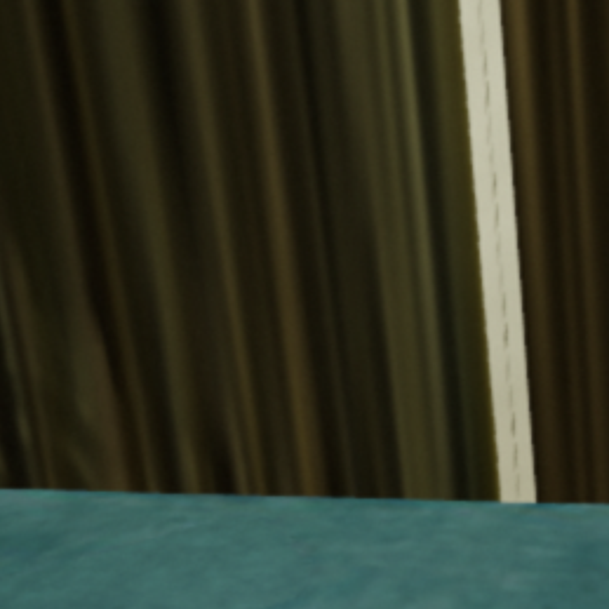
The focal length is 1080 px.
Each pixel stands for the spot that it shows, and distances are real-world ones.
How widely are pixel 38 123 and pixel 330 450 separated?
366 mm

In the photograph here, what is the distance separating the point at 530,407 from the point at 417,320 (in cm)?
15.8

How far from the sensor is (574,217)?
101.1 centimetres

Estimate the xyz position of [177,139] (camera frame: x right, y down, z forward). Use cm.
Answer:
(-9.6, -12.5, 85.1)

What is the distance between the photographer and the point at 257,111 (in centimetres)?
88.8

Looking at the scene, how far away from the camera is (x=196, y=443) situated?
34.51 inches

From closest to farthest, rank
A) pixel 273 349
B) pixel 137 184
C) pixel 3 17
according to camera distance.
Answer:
pixel 3 17 < pixel 137 184 < pixel 273 349

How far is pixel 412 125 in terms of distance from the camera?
38.44 inches

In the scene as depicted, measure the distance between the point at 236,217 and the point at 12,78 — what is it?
19.8 cm

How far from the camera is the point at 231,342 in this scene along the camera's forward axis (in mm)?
889

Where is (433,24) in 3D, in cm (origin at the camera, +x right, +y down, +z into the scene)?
(11.6, -24.8, 98.2)

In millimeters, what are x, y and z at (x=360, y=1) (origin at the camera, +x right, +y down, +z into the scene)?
(49, -254, 937)

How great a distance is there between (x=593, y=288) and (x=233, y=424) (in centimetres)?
37.5

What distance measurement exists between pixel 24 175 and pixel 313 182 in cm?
24.5

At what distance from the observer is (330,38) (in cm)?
92.2

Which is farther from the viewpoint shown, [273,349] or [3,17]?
[273,349]

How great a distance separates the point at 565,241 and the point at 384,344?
0.20 m

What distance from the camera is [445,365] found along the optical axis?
3.342ft

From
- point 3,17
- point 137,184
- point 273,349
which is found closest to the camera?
point 3,17

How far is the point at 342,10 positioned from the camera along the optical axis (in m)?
0.93

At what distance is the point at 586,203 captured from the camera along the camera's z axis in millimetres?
1007
